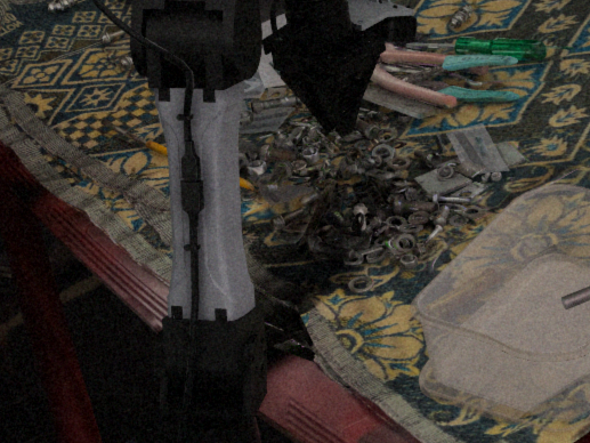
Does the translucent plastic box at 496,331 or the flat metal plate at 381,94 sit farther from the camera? The flat metal plate.
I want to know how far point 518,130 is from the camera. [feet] Roughly 8.4 feet.
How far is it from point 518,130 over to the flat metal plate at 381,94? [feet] Roughly 0.5 feet.
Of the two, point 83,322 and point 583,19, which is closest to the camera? Point 583,19.
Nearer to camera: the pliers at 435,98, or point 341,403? Point 341,403.
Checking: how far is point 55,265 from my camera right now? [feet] Roughly 12.7 feet.
